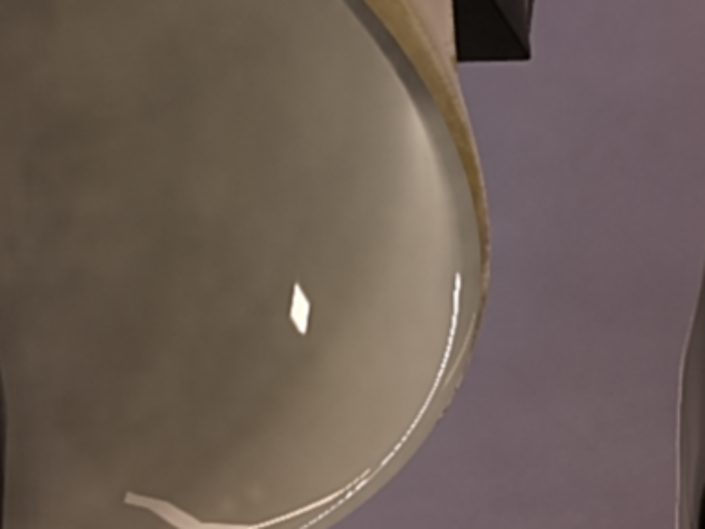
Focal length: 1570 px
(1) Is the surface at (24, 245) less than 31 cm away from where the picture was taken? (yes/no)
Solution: yes
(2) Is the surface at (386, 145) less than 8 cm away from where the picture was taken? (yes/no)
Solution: no
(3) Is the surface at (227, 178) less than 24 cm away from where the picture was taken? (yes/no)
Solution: yes
